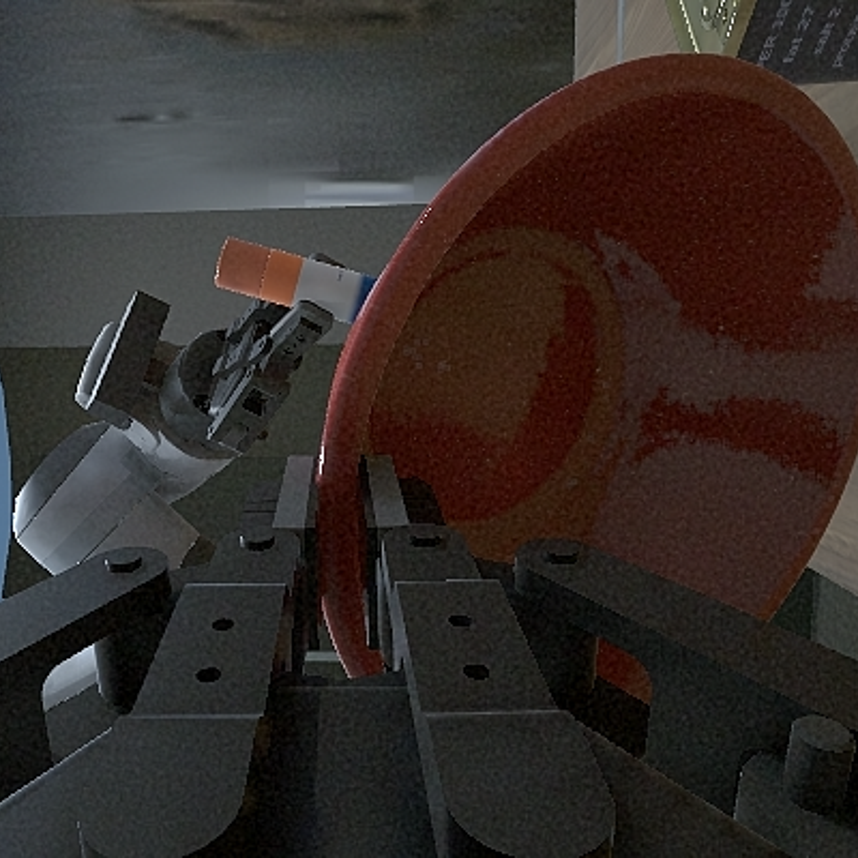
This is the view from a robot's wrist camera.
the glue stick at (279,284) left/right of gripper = left
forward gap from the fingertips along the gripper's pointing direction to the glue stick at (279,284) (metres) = 0.27
